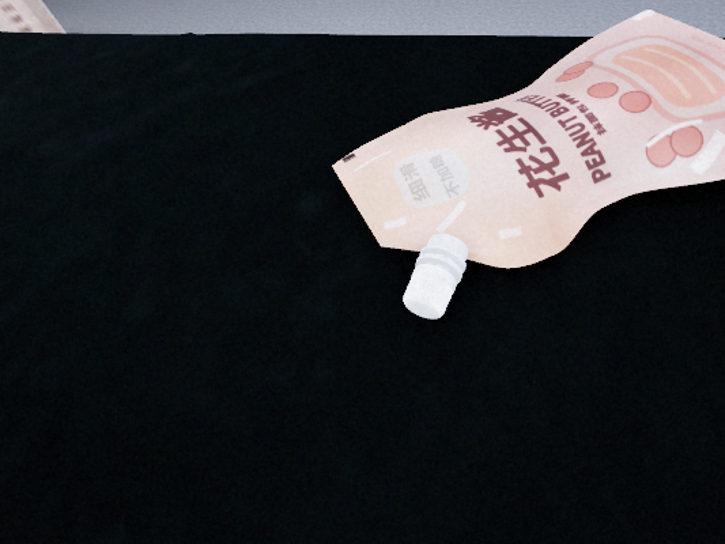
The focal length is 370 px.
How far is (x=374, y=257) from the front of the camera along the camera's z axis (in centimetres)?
15.8

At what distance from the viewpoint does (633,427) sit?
0.11 metres

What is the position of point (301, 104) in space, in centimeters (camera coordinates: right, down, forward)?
(-3.7, -10.2, 23.0)

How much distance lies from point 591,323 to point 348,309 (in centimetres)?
8.9

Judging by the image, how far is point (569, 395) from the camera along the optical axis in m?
0.12

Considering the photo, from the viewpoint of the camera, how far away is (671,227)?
142 mm

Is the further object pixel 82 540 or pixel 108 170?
pixel 108 170

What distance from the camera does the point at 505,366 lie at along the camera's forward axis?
0.12 m

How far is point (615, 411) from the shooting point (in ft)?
0.36

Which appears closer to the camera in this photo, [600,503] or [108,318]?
[600,503]

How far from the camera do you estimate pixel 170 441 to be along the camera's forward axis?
0.427 ft

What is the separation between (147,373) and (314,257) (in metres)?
0.08

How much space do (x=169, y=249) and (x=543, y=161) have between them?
16.9 cm

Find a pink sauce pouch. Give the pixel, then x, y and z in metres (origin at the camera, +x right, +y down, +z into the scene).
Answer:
[471,195], at (0.044, -0.031, 0.145)

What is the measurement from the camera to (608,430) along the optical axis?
108 millimetres

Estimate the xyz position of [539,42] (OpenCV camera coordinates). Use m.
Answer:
(0.113, -0.146, 0.229)

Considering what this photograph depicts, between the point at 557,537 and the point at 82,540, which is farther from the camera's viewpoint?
the point at 82,540

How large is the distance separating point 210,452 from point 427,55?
0.814 ft
